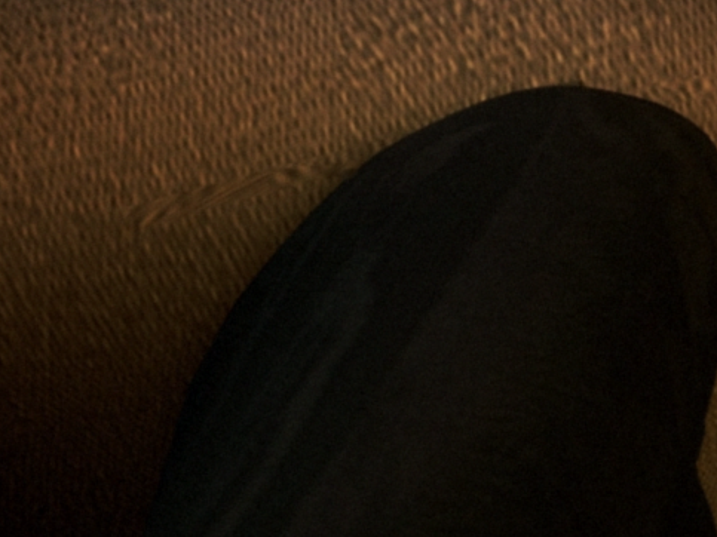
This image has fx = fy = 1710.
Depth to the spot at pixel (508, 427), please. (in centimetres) 40.6
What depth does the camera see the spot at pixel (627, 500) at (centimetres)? 41.8
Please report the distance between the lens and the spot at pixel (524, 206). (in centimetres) 46.3
